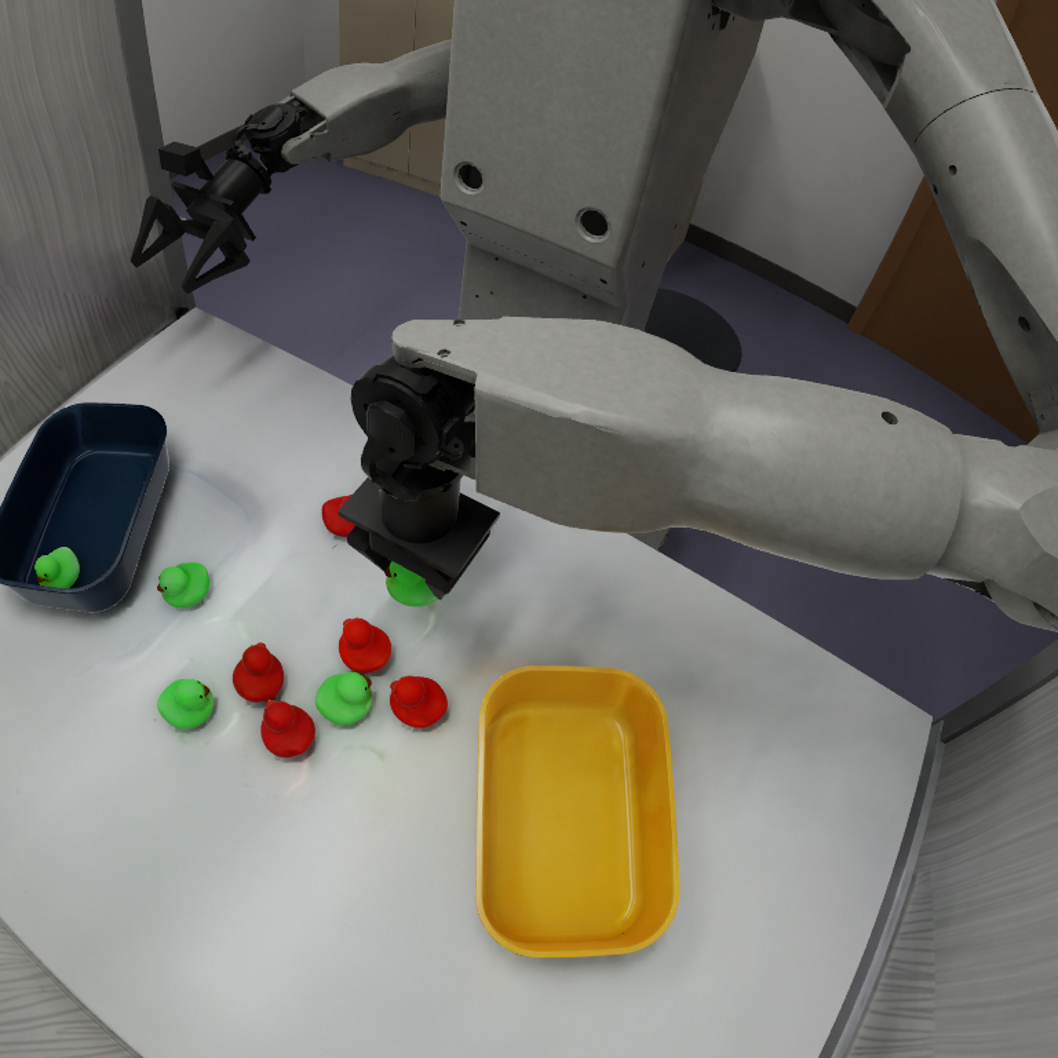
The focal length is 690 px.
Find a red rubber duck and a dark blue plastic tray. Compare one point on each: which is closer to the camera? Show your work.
Red rubber duck: at (411, 707), depth ≈ 59.1 cm
Dark blue plastic tray: at (76, 495), depth ≈ 72.4 cm
Compare the depths: 59.1 < 72.4
Answer: red rubber duck
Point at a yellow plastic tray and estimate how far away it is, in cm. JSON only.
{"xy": [604, 733], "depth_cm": 60.5}
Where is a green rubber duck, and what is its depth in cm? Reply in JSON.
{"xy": [199, 701], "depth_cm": 57.0}
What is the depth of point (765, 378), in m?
0.34
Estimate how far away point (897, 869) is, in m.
0.58
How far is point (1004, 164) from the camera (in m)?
0.28
